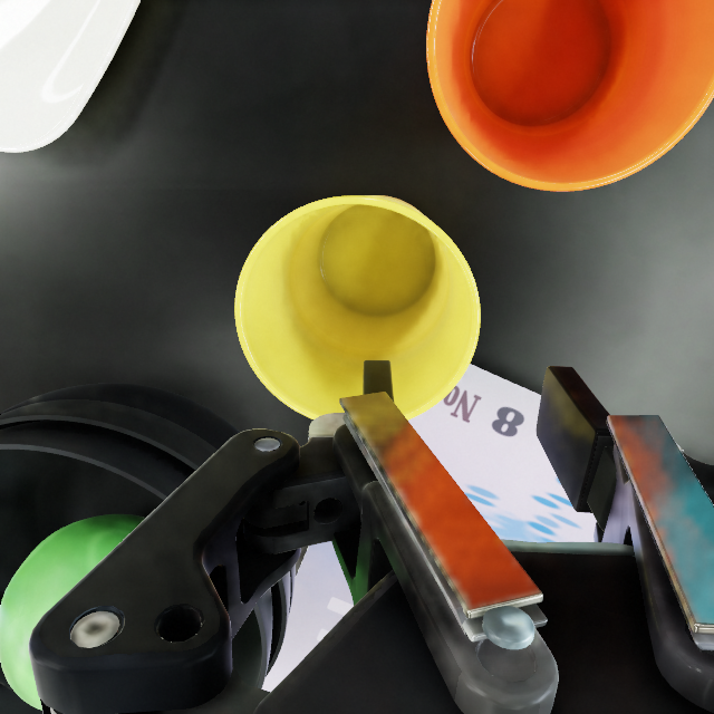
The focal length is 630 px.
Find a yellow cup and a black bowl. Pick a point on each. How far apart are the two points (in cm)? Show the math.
Yellow cup: pixel (380, 296), depth ~ 27.7 cm
Black bowl: pixel (209, 422), depth ~ 26.6 cm
Difference in the image plane ~ 9.1 cm
Depth difference = 27.7 - 26.6 = 1.1 cm
Straight-line distance = sqrt(difference in the image plane**2 + depth difference**2) = sqrt(9.1**2 + 1.1**2) = 9.2 cm
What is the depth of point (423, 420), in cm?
29.5
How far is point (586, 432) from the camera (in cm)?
13.8
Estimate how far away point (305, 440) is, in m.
0.32
